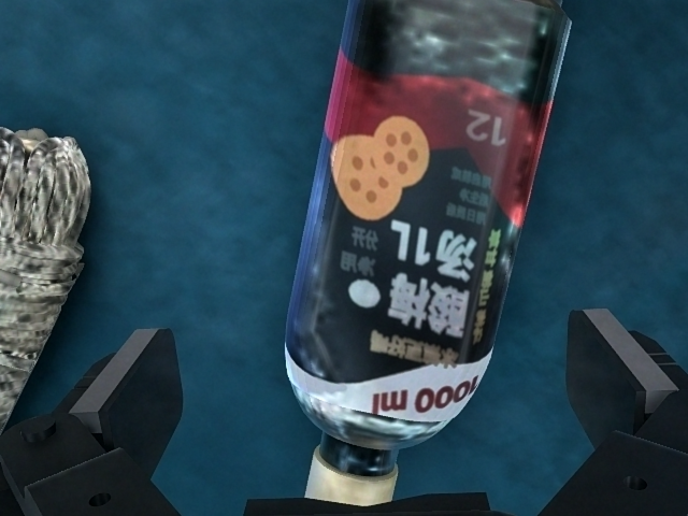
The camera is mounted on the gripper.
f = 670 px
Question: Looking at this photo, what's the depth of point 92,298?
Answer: 10 inches

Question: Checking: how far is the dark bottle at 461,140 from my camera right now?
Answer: 7 inches

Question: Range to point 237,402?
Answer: 11 inches

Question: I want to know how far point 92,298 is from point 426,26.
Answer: 7 inches

